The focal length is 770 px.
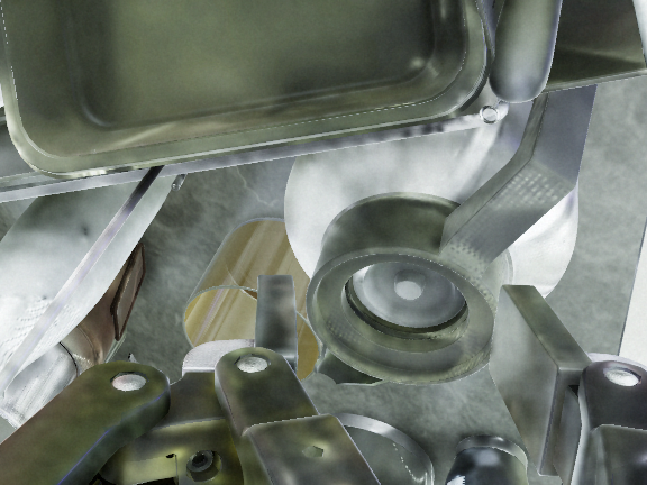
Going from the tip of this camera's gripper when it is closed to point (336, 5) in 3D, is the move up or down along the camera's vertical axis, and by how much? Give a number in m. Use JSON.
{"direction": "up", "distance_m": 0.116}

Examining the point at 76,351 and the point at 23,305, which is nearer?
the point at 23,305

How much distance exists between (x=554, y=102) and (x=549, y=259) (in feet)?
0.334

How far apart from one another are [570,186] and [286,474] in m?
0.260

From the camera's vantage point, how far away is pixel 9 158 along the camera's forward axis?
0.436 metres

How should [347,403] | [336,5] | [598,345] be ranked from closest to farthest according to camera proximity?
[336,5]
[598,345]
[347,403]

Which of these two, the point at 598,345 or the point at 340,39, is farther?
the point at 598,345

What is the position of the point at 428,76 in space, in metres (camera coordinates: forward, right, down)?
(0.308, 0.042, -0.066)

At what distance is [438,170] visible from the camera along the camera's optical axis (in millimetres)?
384

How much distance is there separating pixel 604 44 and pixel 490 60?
0.164 feet

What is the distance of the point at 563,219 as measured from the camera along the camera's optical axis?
1.315ft

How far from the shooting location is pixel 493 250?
35.0cm

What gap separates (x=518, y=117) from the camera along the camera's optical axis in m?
0.399

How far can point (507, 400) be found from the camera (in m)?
0.158

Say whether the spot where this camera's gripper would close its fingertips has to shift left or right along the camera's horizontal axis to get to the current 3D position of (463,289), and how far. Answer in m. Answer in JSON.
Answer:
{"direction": "right", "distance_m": 0.052}

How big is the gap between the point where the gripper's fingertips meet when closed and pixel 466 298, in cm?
21.6

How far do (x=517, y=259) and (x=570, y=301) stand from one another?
0.190 meters

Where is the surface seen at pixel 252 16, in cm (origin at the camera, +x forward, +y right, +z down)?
(32.8, -3.1, -9.7)

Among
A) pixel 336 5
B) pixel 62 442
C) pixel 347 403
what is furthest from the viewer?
pixel 347 403

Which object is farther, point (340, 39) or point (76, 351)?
point (76, 351)

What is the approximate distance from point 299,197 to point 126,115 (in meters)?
0.119

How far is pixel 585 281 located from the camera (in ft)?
1.816

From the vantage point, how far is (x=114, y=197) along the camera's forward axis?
1.590 feet

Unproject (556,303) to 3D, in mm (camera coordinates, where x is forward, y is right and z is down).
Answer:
(574, 170, 45)

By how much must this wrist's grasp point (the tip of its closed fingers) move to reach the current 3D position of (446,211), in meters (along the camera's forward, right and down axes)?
(0.210, 0.045, -0.032)

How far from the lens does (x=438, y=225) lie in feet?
1.214

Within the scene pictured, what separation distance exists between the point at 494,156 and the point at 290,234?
129mm
